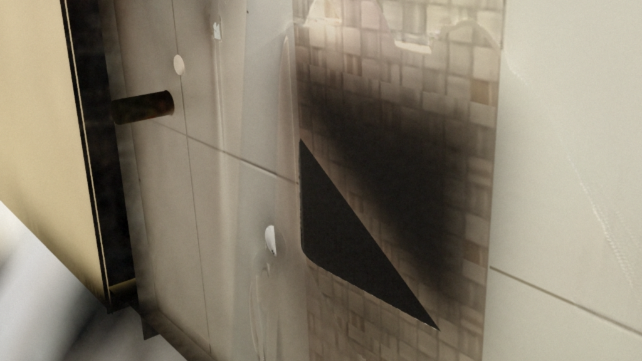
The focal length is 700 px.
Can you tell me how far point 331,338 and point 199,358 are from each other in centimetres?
48.9

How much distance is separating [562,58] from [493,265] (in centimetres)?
24.8

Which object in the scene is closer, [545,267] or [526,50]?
[526,50]

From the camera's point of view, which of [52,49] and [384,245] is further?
[52,49]

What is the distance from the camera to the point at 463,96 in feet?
2.462

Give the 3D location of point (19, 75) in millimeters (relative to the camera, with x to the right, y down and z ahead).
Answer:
(-823, -286, 1905)

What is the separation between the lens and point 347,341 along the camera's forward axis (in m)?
1.048

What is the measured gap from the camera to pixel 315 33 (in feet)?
3.018

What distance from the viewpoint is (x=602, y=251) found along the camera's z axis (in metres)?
0.665

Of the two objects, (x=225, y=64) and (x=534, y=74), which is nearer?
(x=534, y=74)

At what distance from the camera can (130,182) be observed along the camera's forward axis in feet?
4.985

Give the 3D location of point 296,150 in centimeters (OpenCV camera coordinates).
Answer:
(-3.5, -4.4, 102.2)

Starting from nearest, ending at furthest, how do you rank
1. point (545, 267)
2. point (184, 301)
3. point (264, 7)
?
point (545, 267) < point (264, 7) < point (184, 301)

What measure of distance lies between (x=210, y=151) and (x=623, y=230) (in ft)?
2.509

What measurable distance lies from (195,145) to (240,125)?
17.3 cm

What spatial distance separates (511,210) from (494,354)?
18.6 cm

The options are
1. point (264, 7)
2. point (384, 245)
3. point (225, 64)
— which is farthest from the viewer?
point (225, 64)

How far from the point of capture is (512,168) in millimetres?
723

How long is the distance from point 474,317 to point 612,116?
307 mm

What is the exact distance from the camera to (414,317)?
90.7 centimetres

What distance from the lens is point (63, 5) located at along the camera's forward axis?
149.0 cm

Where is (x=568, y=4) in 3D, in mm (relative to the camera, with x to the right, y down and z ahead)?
(222, -158, 627)

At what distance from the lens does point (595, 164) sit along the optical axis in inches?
25.46
